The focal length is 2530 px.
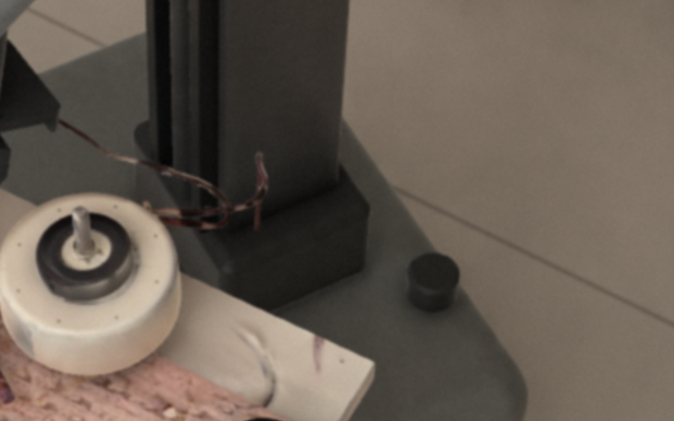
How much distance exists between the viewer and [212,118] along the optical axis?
177.4 cm

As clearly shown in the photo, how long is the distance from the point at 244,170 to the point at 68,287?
61.5 centimetres

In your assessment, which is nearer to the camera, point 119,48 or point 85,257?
point 85,257

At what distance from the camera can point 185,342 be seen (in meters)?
1.280

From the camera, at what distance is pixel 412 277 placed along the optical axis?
193.4cm

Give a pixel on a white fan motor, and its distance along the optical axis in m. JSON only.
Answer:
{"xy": [50, 266], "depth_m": 1.225}

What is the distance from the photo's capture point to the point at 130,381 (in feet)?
4.132

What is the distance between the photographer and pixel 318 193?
6.244ft

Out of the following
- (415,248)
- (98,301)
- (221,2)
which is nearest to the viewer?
(98,301)

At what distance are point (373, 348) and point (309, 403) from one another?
2.200ft

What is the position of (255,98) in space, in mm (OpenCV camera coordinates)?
(-57, -78, 1766)

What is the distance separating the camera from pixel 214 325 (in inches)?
50.63

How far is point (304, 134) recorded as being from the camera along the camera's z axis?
1833 millimetres

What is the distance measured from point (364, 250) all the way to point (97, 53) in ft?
1.021

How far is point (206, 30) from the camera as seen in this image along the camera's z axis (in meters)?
1.693

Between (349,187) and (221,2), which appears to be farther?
(349,187)

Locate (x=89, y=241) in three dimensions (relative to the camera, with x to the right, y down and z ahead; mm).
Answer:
(-119, 15, 1222)

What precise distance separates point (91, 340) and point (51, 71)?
2.927ft
